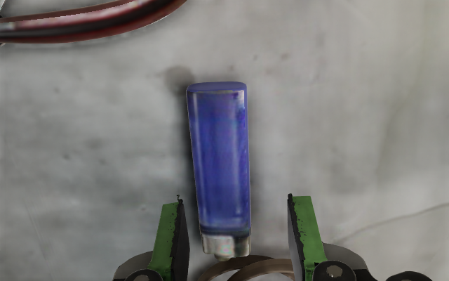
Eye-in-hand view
(1) how far do the fingers have to go forward to get to the spot at pixel (332,97)
Solution: ~2.3 centimeters
(2) Is the brown ring at (245,272) less than 2 centimeters from where the fingers end?
Solution: Nope
(3) does the gripper's pointing line pass within 1 centimeter of the blue lighter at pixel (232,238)
Solution: Nope
(4) how do i move the hand so it points straight at the dark red handled pliers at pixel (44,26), left/right and up/down
Solution: 6.9 centimeters left, 7.2 centimeters up
(5) Am I, at my fingertips, closer than 16 centimeters to the spot at pixel (41,117)?
Solution: Yep
(6) The spot at pixel (332,97), relative to the gripper: left side or right side?
Solution: Right
(7) In the approach direction, what's the distance between the fingertips and the dark red handled pliers?
Solution: ~1.2 centimeters
